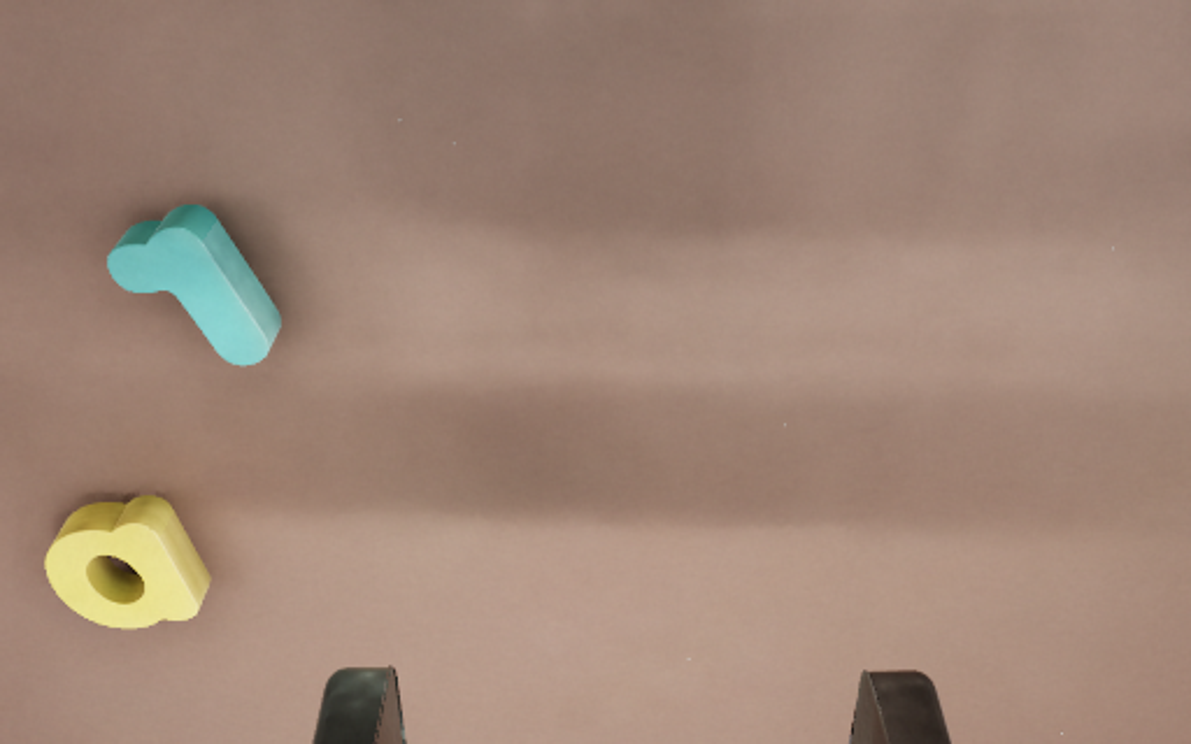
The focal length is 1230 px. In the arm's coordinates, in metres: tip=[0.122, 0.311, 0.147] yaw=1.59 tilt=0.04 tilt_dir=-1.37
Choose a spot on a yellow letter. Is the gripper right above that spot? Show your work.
Yellow letter: at (87, 580)
Spot straight below the gripper: (631, 312)
Gap right in the image ~ -0.099 m
Gap up in the image ~ -0.055 m
Image right, in the arm's axes = (cos(yaw), sin(yaw)) = (cos(1.59), sin(1.59)) = (-0.019, 1.000)
Image up, in the arm's axes = (-sin(yaw), cos(yaw)) = (-1.000, -0.019)
Move = gap right * image right + gap up * image up = -0.099 * (-0.019, 1.000) + (-0.055) * (-1.000, -0.019) = (0.057, -0.098) m
Target = tip + move = (0.122, 0.311) + (0.057, -0.098) = (0.179, 0.213) m
Distance to move = sqrt(0.057**2 + (-0.098)**2) = 0.113 m
Lined up (within 0.02 m)? 0.113 >= 0.02, so no
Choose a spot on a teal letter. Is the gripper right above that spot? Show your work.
Teal letter: at (236, 312)
Spot straight below the gripper: (631, 312)
Gap right in the image ~ -0.062 m
Gap up in the image ~ 0.003 m
Image right, in the arm's axes = (cos(yaw), sin(yaw)) = (cos(1.59), sin(1.59)) = (-0.019, 1.000)
Image up, in the arm's axes = (-sin(yaw), cos(yaw)) = (-1.000, -0.019)
Move = gap right * image right + gap up * image up = -0.062 * (-0.019, 1.000) + 0.003 * (-1.000, -0.019) = (-0.002, -0.062) m
Target = tip + move = (0.122, 0.311) + (-0.002, -0.062) = (0.120, 0.249) m
Distance to move = sqrt((-0.002)**2 + (-0.062)**2) = 0.062 m
Lined up (within 0.02 m)? 0.062 >= 0.02, so no
